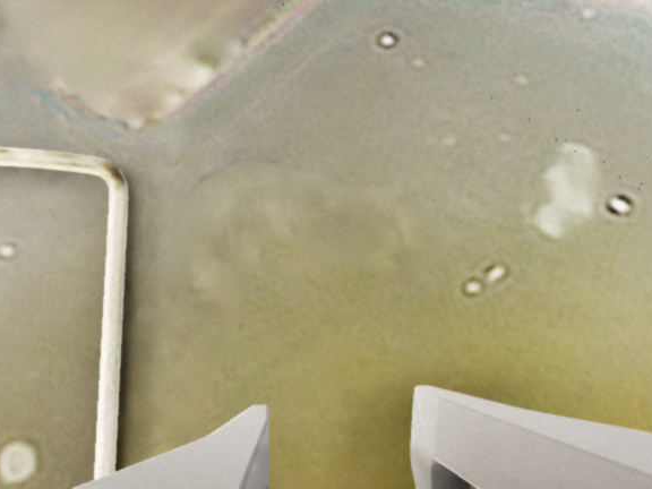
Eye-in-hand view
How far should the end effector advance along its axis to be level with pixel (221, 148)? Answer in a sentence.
The axial distance from the jaws to pixel (221, 148) is 2.4 in.

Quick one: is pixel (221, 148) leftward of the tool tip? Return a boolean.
True

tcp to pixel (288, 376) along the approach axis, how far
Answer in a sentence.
The along-axis distance from the fingertips to pixel (288, 376) works out to 1.3 in.

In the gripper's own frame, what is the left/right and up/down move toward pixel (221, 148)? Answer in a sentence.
The in-plane displacement from the gripper axis to pixel (221, 148) amounts to 0.9 in to the left and 1.6 in up.

